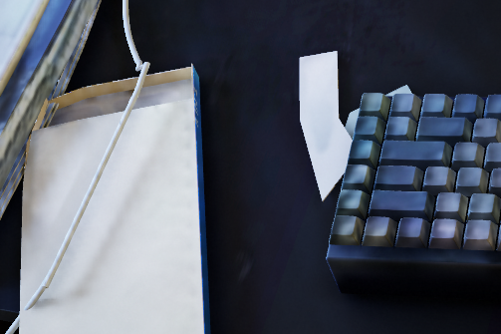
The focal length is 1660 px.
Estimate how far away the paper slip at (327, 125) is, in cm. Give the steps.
Physical size ≈ 2.5 cm
Opposite edges: (302, 130), (342, 123)
Size in pixels = √((342 - 302)² + (130 - 123)²) = 41 px
Depth = focal length · physical size / size in pixels = 1660 · 2.5 / 41 = 101.2 cm
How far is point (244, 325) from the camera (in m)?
0.969
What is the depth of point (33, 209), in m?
1.026
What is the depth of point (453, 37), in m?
1.046
